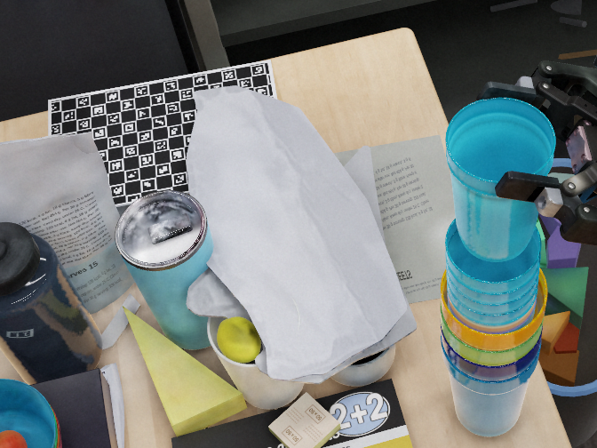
In the real scene, the white crumpled sheet at (264, 170) and the yellow wedge at (203, 404) are separated by 24 cm, point to point.
Taking depth into account, pixel (491, 408) and the light blue cup at (485, 133) are 33 cm apart.
In camera coordinates, the yellow wedge at (203, 404) has a depth of 109 cm.
Seen from the camera, the light blue cup at (485, 133) lies at a depth of 78 cm.
The distance between the lens and the white crumpled sheet at (264, 170) is 115 cm.
Depth comparison of pixel (439, 142) and pixel (202, 256): the farther is pixel (439, 142).
In this photo, of pixel (273, 2) and pixel (23, 313), the one closer to the camera is pixel (23, 313).
